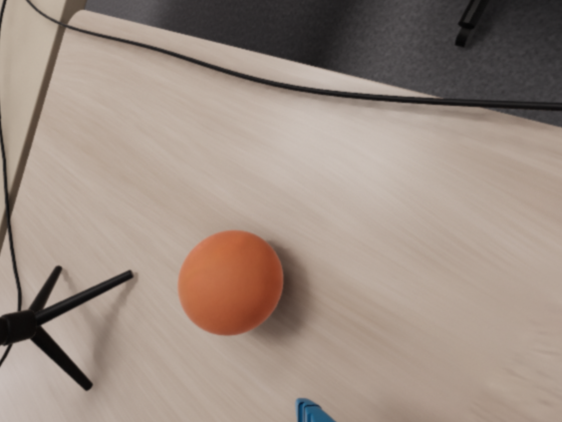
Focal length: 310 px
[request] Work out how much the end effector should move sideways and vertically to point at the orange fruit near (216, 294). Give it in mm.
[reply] left 27 millimetres, up 49 millimetres
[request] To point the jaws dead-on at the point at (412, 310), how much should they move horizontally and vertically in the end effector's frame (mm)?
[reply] right 92 millimetres, up 37 millimetres
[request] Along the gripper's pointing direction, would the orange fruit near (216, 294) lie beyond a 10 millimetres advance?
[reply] yes
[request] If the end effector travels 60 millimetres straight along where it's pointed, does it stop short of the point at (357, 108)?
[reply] no
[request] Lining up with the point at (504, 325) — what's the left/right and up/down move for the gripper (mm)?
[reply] right 131 millimetres, up 36 millimetres
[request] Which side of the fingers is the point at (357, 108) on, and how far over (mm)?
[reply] right 67 millimetres
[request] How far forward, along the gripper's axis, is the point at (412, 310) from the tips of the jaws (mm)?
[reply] about 35 millimetres
